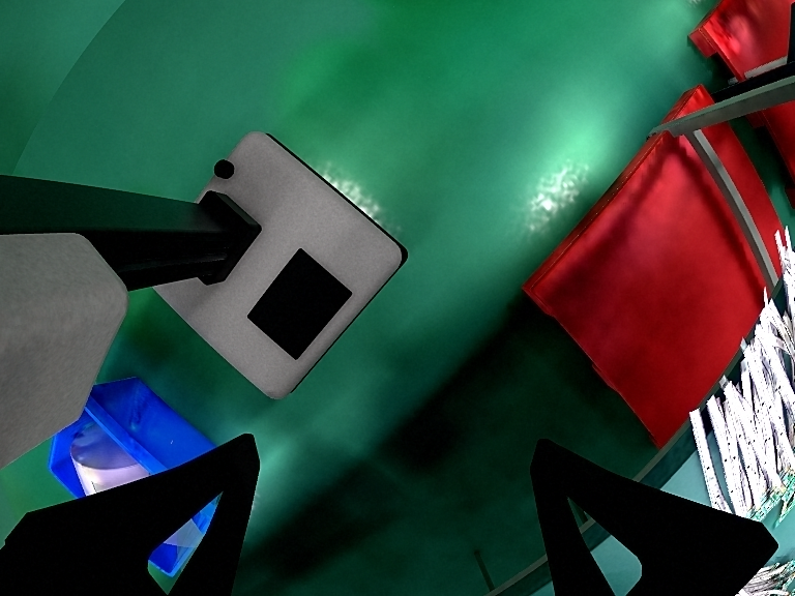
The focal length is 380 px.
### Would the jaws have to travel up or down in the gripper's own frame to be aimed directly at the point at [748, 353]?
down

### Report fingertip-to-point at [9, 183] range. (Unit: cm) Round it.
~42 centimeters

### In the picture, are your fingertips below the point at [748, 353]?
yes

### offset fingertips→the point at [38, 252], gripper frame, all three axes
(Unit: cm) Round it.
24 centimeters to the left; 6 centimeters up; 8 centimeters forward

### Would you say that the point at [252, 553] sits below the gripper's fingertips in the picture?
yes

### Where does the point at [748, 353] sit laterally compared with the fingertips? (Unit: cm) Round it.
27 centimeters to the right

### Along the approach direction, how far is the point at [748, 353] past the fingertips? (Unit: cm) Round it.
~8 centimeters

